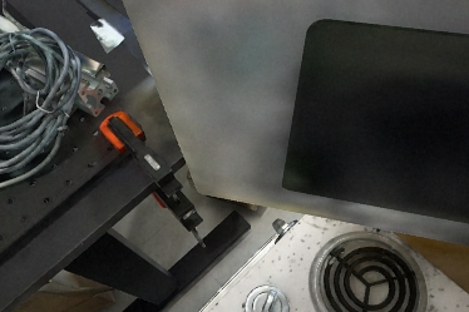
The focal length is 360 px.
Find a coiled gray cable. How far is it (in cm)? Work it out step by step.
Position in the image: (58, 119)
Endpoints: (5, 32), (31, 158)
Span in pixels = sqrt((31 - 5)**2 + (158 - 32)**2) = 129 px
Actual span ~ 12.4 cm
Distance from the camera = focal length * actual span / span in pixels = 360 * 12.4 / 129 = 34.6 cm
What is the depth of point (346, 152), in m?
0.14
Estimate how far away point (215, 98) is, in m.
0.13
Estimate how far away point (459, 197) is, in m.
0.15
